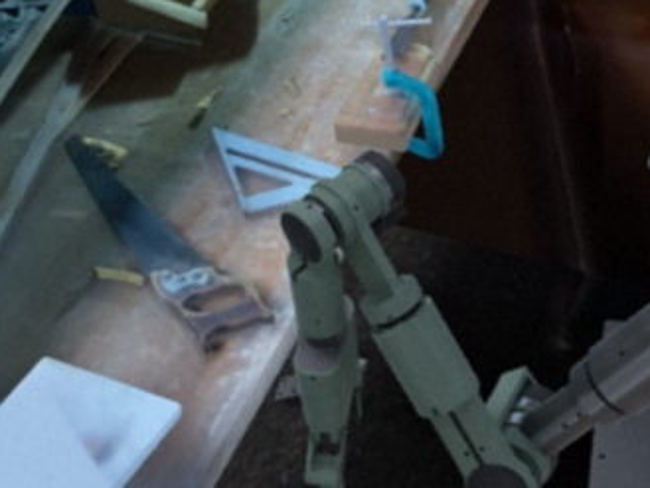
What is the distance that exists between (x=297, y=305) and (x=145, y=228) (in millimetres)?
754

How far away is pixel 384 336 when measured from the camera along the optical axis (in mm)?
1341

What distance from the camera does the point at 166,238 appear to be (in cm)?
206.7

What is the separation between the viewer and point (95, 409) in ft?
5.795

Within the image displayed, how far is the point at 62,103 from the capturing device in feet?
7.440

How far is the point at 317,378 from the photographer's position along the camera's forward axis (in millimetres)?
1389

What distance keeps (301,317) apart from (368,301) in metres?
0.066

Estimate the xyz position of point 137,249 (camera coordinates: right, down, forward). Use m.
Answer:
(-0.251, 0.008, 2.059)

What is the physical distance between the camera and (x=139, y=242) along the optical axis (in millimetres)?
2069

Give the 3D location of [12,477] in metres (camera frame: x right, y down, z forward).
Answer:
(-0.348, 0.261, 1.726)

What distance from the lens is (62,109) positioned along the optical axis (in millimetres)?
2259

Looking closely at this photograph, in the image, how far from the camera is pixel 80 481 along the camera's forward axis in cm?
170.8
